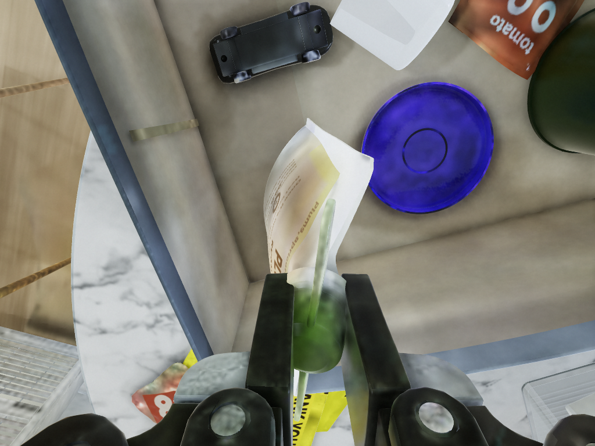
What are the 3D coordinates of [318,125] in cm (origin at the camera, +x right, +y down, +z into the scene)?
(1.4, -6.5, 23.0)

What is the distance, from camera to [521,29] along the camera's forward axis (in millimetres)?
206

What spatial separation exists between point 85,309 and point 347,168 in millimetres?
283

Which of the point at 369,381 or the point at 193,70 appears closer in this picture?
the point at 369,381

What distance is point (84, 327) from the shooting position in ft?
0.954

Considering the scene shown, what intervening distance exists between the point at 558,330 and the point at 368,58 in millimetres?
180

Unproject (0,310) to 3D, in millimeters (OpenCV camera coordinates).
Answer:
(-977, 289, 1141)

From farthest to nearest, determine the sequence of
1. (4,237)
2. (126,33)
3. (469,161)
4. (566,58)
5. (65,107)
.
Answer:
(4,237)
(65,107)
(469,161)
(566,58)
(126,33)

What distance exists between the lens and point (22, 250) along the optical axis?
3.487ft

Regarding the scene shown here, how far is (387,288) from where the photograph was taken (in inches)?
8.69

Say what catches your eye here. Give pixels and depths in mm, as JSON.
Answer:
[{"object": "blue lid", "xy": [432, 163], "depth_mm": 237}, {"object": "small packet", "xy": [301, 186], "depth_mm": 112}]

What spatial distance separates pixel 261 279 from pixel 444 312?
13.5 cm

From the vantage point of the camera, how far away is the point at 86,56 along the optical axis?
126 mm

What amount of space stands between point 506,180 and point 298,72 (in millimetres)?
162

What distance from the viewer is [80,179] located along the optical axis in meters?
0.247

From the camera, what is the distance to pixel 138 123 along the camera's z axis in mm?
152

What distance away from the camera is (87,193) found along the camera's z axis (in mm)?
250

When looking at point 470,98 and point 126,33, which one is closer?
point 126,33
